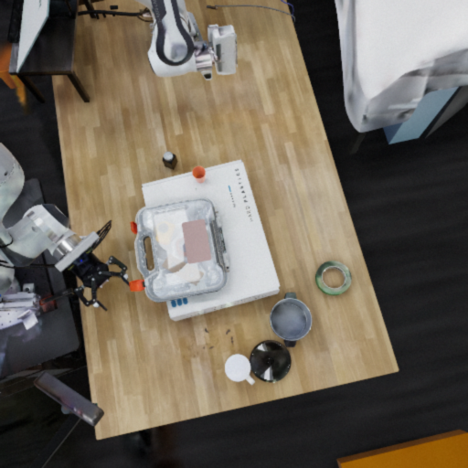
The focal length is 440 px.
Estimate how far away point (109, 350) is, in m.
1.342
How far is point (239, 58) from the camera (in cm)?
160.1
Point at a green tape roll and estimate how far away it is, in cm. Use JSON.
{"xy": [345, 274], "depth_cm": 135.9}
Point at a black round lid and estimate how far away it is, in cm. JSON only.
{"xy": [269, 353], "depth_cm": 131.1}
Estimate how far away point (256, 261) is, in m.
1.286
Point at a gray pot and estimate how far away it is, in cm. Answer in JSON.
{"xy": [286, 316], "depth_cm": 135.0}
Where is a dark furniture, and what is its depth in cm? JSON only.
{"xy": [47, 51], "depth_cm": 140.0}
